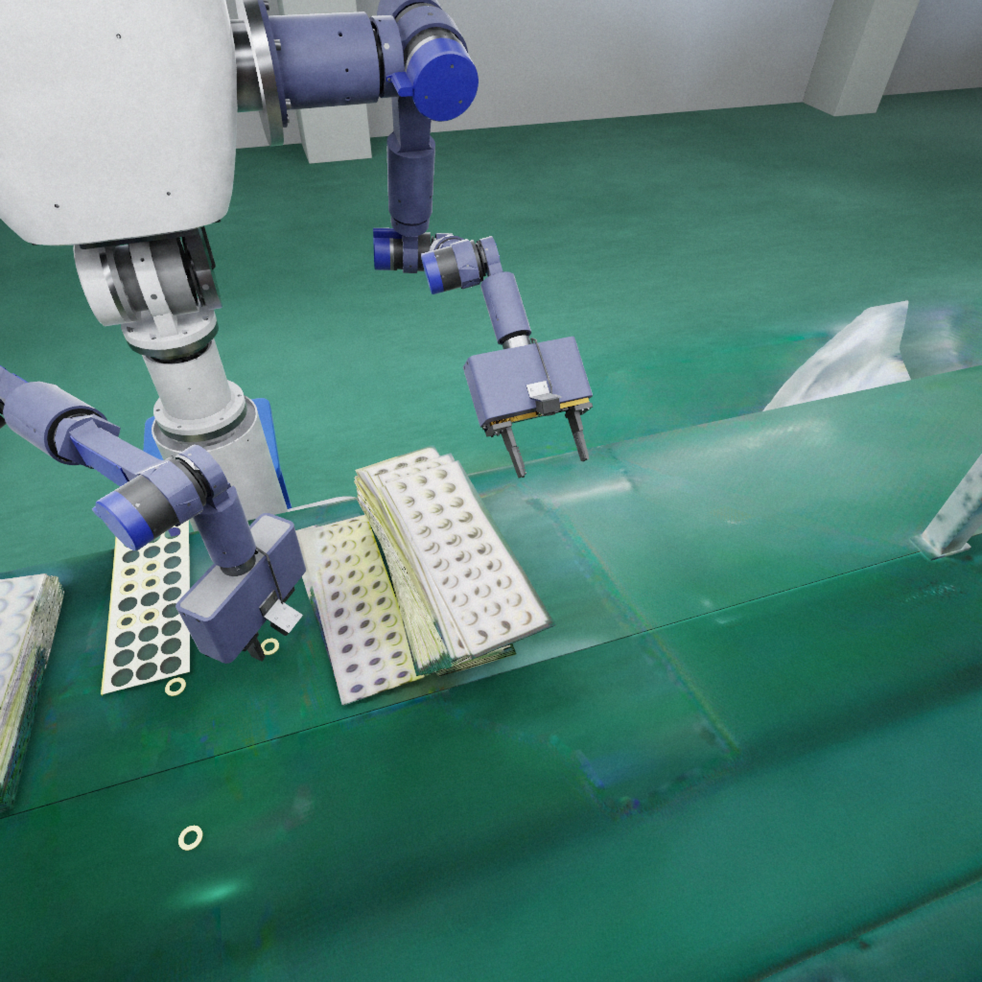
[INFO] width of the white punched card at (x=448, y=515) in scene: 10.5 centimeters
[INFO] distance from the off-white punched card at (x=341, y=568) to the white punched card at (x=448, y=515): 19.5 centimeters
